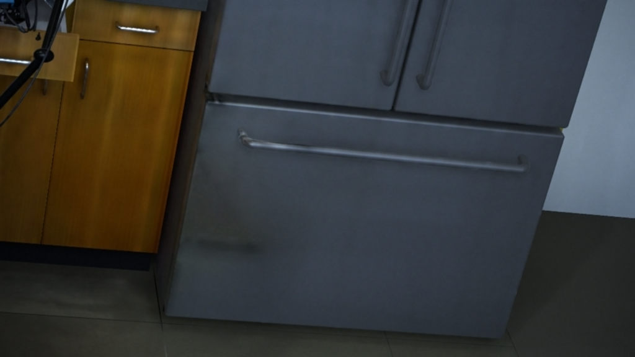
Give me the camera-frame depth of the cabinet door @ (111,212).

4.39 metres

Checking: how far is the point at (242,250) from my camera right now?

4.27 metres

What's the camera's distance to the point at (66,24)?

3.97 metres

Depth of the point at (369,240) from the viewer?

4.32 metres

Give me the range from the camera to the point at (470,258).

4.40 metres

